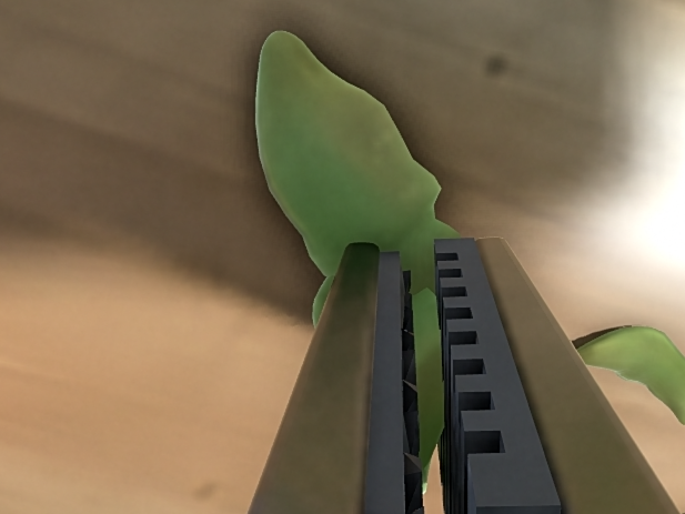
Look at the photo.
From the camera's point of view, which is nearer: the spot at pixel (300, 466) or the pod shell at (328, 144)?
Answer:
The spot at pixel (300, 466)
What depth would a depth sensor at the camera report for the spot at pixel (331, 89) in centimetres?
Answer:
6.8 centimeters
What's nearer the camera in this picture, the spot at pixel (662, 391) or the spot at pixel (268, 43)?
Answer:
The spot at pixel (268, 43)
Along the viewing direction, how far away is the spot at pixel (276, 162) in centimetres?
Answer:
7.1 centimeters
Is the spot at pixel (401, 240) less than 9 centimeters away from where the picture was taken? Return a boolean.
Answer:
True
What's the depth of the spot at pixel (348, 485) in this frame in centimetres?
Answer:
3.4 centimeters
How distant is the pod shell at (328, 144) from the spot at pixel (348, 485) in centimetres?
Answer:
4.0 centimeters
